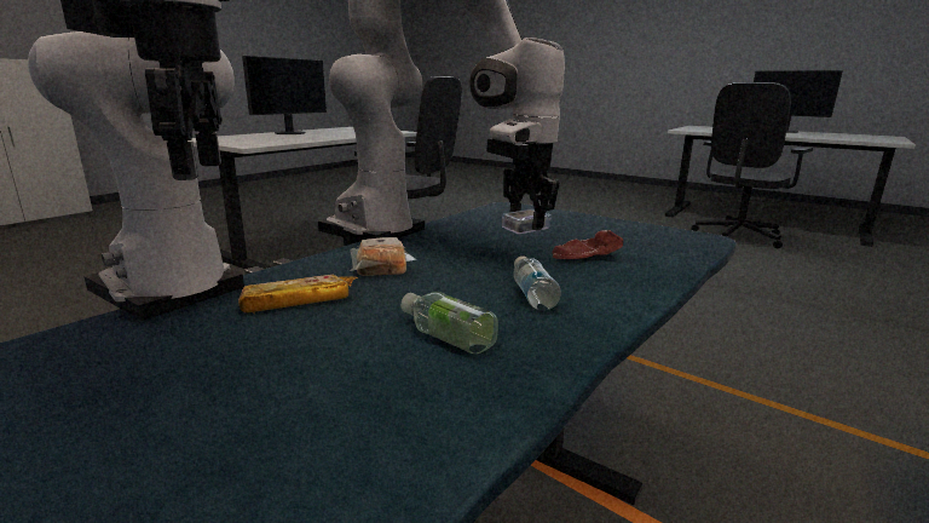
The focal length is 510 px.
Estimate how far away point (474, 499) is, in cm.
45.1
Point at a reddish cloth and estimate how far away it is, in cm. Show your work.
Position in the image: (598, 243)
Edge pixels: (552, 250), (622, 239)
Apparent size = sqrt((622 - 552)^2 + (250 - 239)^2) = 71 px
Real size: about 14.8 cm
Depth = focal length * real size / apparent size = 510 * 14.8 / 71 = 106.3 cm
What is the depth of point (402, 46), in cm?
111.2
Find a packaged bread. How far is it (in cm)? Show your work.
Position in the image: (392, 256)
Edge pixels: (352, 257), (409, 255)
Apparent size = sqrt((409 - 352)^2 + (257 - 255)^2) = 57 px
Real size: about 11.5 cm
Depth = focal length * real size / apparent size = 510 * 11.5 / 57 = 102.9 cm
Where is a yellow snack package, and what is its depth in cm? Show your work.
Position in the image: (324, 286)
Edge pixels: (238, 301), (348, 287)
Apparent size = sqrt((348 - 238)^2 + (301 - 287)^2) = 111 px
Real size: about 17.0 cm
Depth = focal length * real size / apparent size = 510 * 17.0 / 111 = 78.1 cm
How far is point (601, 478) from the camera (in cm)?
142.4
